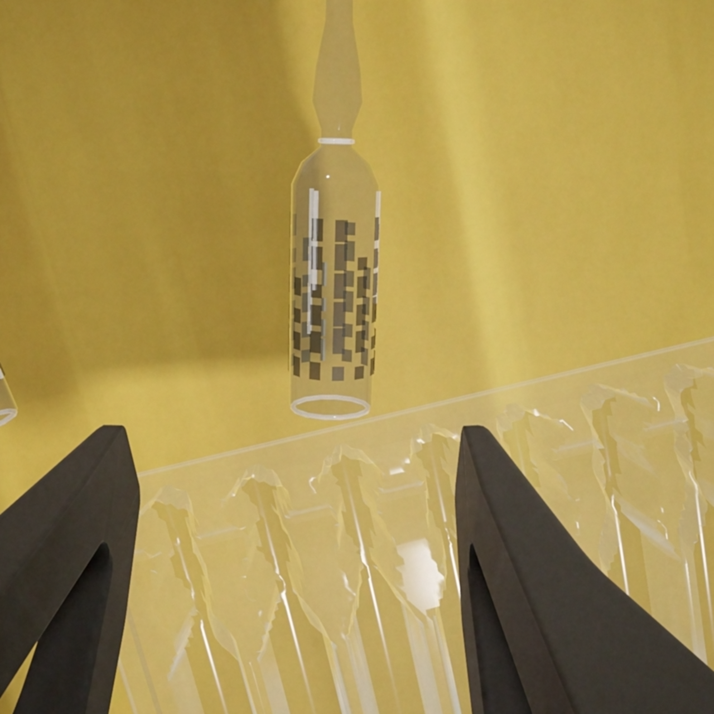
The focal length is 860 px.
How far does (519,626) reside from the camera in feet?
0.252

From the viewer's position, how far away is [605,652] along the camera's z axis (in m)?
0.066

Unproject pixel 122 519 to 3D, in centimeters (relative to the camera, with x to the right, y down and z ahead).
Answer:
(-3.0, 2.1, 10.9)

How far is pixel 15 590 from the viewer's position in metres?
0.077

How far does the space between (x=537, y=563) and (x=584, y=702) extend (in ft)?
0.059

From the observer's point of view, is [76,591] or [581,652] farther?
[76,591]

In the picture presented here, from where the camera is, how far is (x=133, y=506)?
0.114 m

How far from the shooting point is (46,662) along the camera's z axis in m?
0.098

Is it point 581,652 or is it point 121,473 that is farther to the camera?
point 121,473

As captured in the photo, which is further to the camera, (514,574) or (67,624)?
(67,624)

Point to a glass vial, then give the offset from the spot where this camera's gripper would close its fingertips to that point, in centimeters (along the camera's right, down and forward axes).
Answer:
(342, 367), offset (0.5, -1.1, 4.6)

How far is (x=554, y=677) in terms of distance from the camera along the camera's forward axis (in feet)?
0.215

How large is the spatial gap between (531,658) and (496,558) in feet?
0.047

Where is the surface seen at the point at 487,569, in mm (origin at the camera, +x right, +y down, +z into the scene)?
(14, 22, 91)

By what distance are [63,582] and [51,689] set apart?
17 mm

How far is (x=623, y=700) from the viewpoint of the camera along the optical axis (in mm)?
61

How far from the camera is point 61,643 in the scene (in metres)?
0.099

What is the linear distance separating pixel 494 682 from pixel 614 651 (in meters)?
0.034
